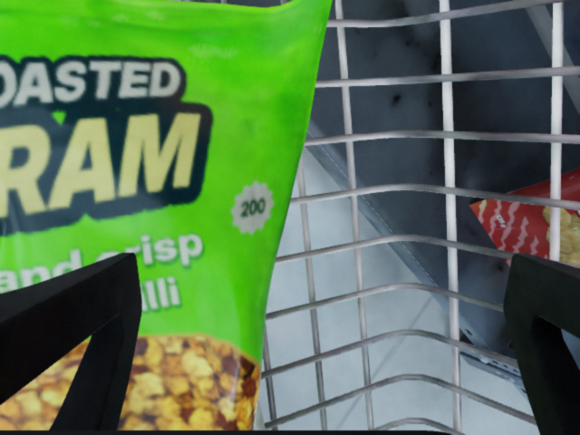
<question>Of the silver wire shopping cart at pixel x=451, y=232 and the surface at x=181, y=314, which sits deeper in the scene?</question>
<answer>silver wire shopping cart at pixel x=451, y=232</answer>
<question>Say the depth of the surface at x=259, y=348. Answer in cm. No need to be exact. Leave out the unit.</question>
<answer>20</answer>
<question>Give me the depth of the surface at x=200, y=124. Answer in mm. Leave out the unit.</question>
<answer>191</answer>
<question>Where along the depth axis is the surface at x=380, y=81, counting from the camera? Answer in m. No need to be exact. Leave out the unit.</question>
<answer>0.25</answer>
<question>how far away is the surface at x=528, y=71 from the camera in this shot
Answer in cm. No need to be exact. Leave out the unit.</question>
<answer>21</answer>
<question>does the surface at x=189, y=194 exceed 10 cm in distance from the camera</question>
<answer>yes</answer>
